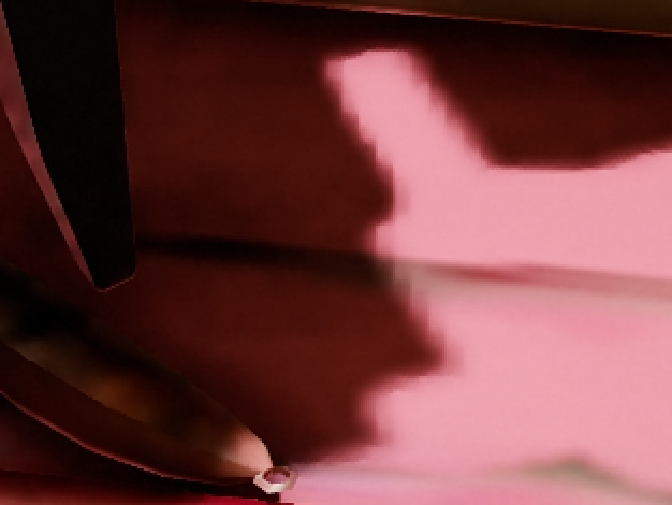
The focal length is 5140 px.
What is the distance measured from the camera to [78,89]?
45.2 cm

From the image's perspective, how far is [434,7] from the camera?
0.509m

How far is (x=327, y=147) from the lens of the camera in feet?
1.640

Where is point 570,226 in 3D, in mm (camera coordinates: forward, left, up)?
(490, -22, 2)

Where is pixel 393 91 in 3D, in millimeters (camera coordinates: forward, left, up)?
(508, -6, 16)

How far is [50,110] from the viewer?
1.484ft

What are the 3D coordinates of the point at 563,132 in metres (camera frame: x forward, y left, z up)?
(0.502, -0.022, 0.012)

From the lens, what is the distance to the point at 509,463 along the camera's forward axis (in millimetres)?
461

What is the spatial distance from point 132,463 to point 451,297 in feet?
0.133

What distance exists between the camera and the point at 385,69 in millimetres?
511

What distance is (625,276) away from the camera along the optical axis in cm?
48.4

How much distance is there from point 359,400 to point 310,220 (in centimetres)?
2.8

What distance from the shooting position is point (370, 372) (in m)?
0.471

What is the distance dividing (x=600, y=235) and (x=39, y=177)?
57 mm

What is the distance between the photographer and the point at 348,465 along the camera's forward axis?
0.460 meters
